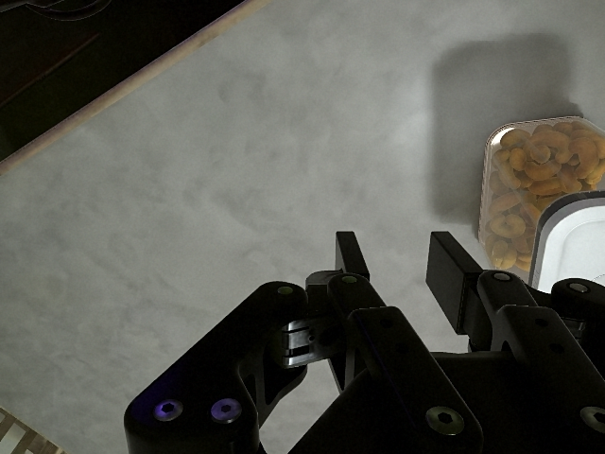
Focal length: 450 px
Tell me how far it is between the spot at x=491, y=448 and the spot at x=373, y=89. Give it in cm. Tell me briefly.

Close to 36.7 cm.

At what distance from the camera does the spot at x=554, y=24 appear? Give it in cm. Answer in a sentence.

The camera is 36.5 cm from the spot at x=554, y=24.

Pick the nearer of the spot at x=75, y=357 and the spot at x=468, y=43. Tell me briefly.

Closer: the spot at x=468, y=43

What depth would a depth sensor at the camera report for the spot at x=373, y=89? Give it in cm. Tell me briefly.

40.2 cm or so.

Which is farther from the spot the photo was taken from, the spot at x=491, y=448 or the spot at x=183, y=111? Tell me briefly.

The spot at x=183, y=111.

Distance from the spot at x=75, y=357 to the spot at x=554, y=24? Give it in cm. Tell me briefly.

Straight line: 68.5 cm.

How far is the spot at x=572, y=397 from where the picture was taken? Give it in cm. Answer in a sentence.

The spot at x=572, y=397 sits about 7.6 cm away.

